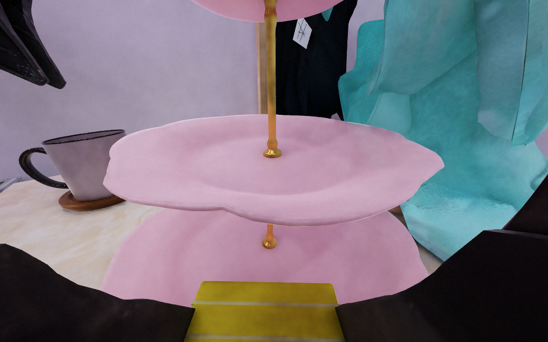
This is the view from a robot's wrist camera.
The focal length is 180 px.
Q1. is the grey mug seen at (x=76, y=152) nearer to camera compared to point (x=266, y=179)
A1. nope

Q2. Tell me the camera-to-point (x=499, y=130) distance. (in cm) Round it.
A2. roughly 10 centimeters

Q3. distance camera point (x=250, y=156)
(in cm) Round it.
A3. roughly 14 centimeters

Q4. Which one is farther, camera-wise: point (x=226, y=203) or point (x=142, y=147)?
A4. point (x=142, y=147)

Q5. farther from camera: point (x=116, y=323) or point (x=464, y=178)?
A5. point (x=464, y=178)

